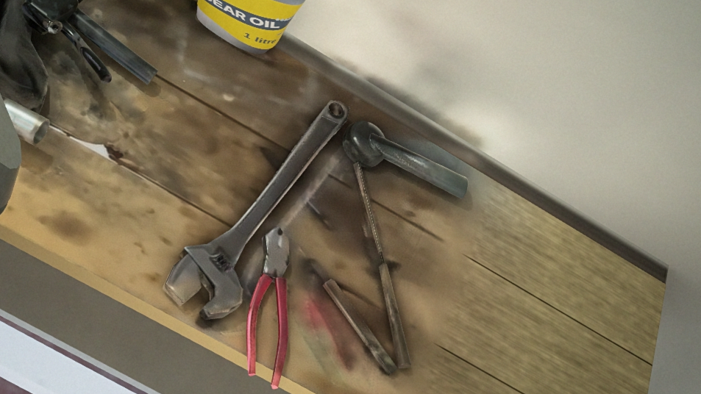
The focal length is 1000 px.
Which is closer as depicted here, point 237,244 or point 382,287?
point 237,244

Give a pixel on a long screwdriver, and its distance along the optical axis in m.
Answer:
[399,355], 1.230 m

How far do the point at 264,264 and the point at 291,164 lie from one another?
0.475ft

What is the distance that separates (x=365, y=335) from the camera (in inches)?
48.30

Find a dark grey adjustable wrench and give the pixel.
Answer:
(215, 265)

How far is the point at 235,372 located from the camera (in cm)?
146.9

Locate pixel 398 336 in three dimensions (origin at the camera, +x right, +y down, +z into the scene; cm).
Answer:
(5.9, 17.2, 124.0)

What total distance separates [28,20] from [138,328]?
47.3 centimetres

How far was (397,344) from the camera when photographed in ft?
4.06

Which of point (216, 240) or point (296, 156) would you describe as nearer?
point (216, 240)

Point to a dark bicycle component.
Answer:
(40, 11)

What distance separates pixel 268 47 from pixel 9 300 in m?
0.50

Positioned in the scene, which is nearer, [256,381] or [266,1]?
[266,1]

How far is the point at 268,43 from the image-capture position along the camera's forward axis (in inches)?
52.67

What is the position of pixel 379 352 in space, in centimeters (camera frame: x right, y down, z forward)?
(3.6, 19.0, 122.5)

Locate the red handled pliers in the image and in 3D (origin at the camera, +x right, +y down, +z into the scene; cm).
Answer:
(272, 270), at (-9.4, 8.8, 120.6)

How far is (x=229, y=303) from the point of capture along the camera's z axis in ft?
3.78

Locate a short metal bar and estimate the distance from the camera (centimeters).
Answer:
[340, 301], 123.3 centimeters

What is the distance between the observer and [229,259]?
3.860 feet

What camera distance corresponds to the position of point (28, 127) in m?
1.11

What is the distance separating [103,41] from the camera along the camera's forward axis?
122.8 cm

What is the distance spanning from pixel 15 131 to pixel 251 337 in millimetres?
430
